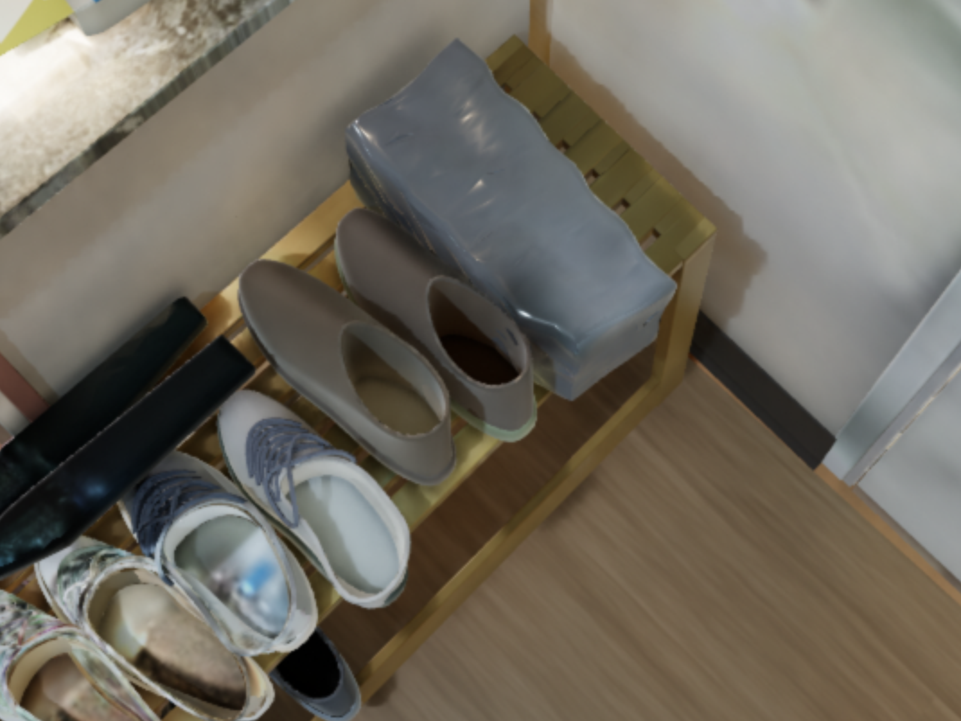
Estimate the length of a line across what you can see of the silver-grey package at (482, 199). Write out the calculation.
Actual size ≈ 29.1 cm
Endpoints: (391, 97), (626, 360)
Size in pixels = sqrt((626 - 391)^2 + (360 - 97)^2) = 353 px
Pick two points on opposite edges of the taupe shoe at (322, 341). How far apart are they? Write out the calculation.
Actual size ≈ 23.3 cm
Endpoints: (242, 273), (456, 455)
Size in pixels = sqrt((456 - 242)^2 + (455 - 273)^2) = 281 px
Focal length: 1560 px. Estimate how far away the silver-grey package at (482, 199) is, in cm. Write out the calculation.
Depth = focal length * actual size / size in pixels = 1560 * 29.1 / 353 = 128.6 cm
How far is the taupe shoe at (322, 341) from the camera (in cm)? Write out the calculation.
Depth = focal length * actual size / size in pixels = 1560 * 23.3 / 281 = 129.4 cm
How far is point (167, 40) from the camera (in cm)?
101.7
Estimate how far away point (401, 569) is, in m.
1.205
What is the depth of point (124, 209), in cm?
113.8
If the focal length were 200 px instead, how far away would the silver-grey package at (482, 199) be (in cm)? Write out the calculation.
Depth = focal length * actual size / size in pixels = 200 * 29.1 / 353 = 16.5 cm
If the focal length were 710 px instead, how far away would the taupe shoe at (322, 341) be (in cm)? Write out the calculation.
Depth = focal length * actual size / size in pixels = 710 * 23.3 / 281 = 58.9 cm
